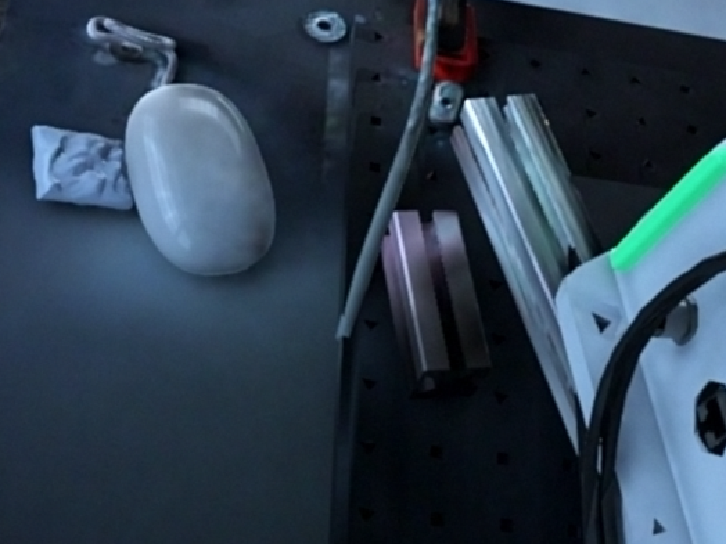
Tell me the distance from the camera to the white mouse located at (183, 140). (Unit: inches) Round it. about 14 inches
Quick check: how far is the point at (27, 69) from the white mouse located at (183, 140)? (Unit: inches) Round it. about 4 inches
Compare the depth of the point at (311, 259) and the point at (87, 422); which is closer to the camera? the point at (87, 422)
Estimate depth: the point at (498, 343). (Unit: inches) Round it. about 15 inches
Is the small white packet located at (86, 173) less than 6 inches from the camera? no
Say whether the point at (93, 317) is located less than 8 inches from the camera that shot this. no
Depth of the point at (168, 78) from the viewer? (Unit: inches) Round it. about 16 inches
